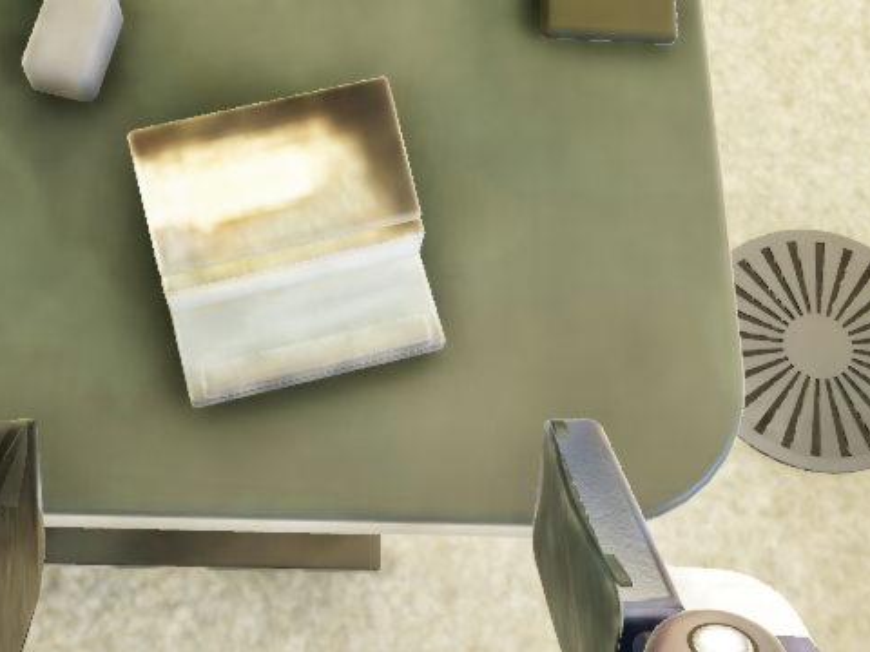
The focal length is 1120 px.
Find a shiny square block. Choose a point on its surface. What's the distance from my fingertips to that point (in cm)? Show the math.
Where the fingertips would meet: at (289, 449), depth ≈ 15.1 cm
Shiny square block: at (260, 292), depth ≈ 18.6 cm
Forward = object depth − fingertip depth = 18.6 − 15.1 = 3.5 cm
Right of the fingertips ≈ -0.6 cm
Down from the fingertips ≈ -2.2 cm
Straight-line distance = √(forward² + right² + down²) = √(3.5² + (-0.6)² + (-2.2)²) = 4.2 cm
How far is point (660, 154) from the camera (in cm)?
19.9
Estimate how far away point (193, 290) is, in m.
0.177
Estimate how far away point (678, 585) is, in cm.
11.5
